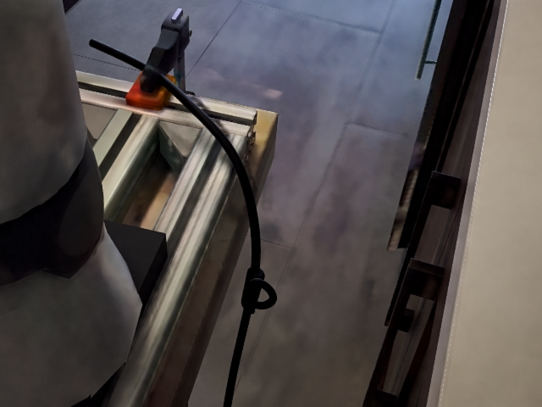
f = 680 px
camera proximity the surface at (314, 347) vs the surface at (222, 196) ... the surface at (222, 196)
distance camera to the surface at (305, 256) ... 1.5 meters
the surface at (442, 159) z distance from camera ... 1.1 meters
